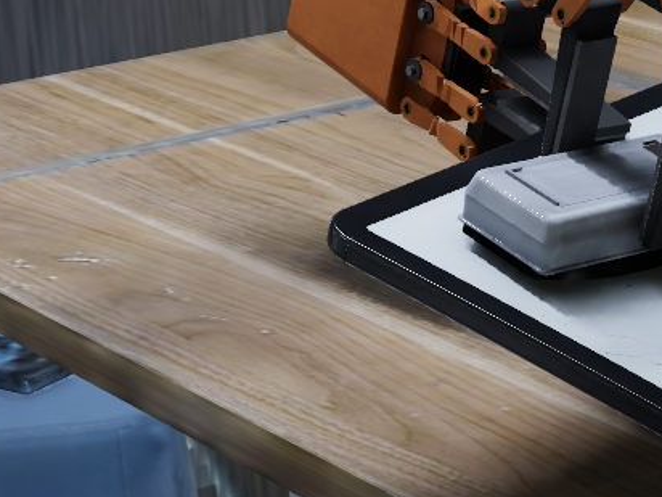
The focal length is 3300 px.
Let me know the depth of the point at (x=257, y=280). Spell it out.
One hundred sixty-one centimetres
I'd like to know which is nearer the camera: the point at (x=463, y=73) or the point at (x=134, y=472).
The point at (x=463, y=73)
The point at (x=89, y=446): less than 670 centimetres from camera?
Yep
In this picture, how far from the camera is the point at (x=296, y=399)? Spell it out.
One hundred forty-three centimetres
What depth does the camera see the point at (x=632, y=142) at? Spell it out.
One hundred thirty-three centimetres
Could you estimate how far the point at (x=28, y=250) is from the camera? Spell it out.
One hundred sixty-nine centimetres
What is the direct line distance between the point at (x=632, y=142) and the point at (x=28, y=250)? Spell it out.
Forty-six centimetres
